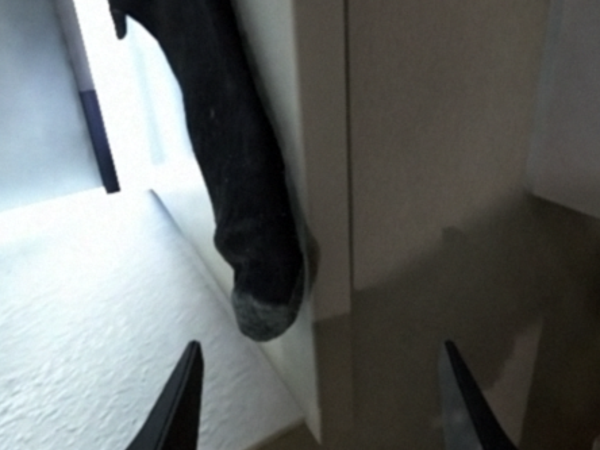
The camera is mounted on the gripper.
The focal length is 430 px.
Input: Is the separation between the surface at <558, 268> and the camera under 70 cm? (Y/N)
Output: Y
Input: in the picture how much farther away the surface at <23, 119> is than the surface at <169, 387>
Report lengths in cm. A rough figure will do.
Output: approx. 31 cm
Input: distance camera the surface at <527, 176>
Report lengths in cm. A rough figure will do.
Output: approx. 26 cm
